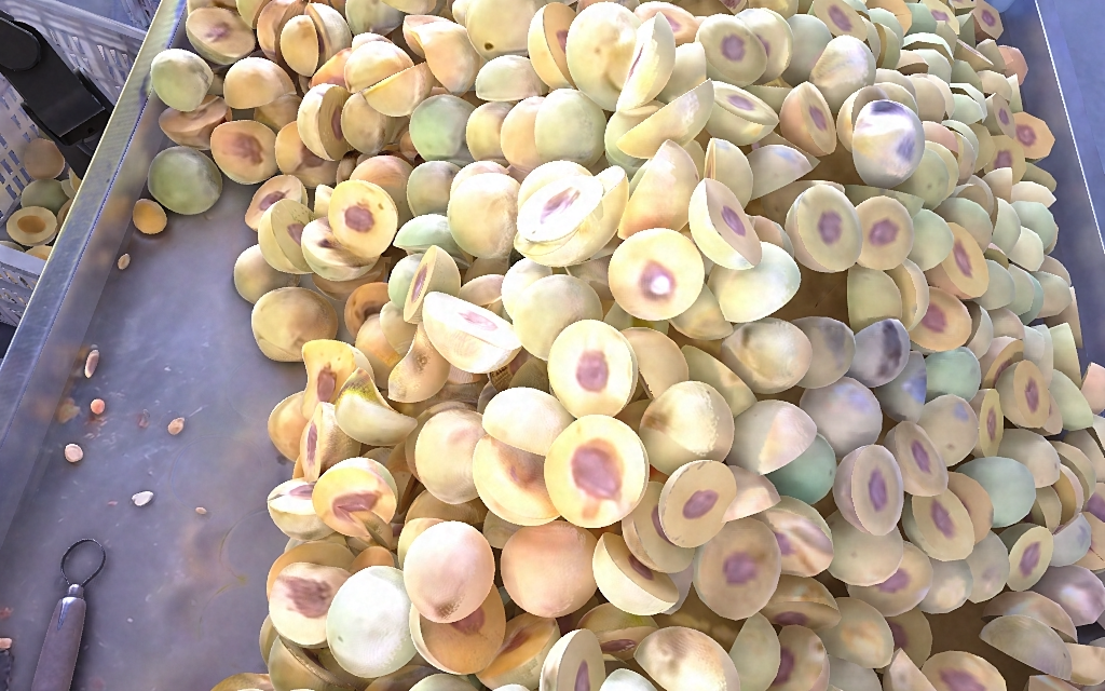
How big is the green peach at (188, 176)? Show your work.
Real size ~ 6.4 cm
Opposite edges: (161, 203), (208, 157)
Size in the image = sqrt((208 - 161)**2 + (203 - 157)**2) = 66 px
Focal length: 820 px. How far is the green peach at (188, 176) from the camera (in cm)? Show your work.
Depth = focal length * real size / size in the image = 820 * 6.4 / 66 = 79.5 cm
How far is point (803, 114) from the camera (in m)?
0.63
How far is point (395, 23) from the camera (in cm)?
82.5
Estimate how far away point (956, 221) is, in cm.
71.4
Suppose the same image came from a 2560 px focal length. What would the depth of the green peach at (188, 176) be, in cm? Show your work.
Depth = focal length * real size / size in the image = 2560 * 6.4 / 66 = 248.2 cm
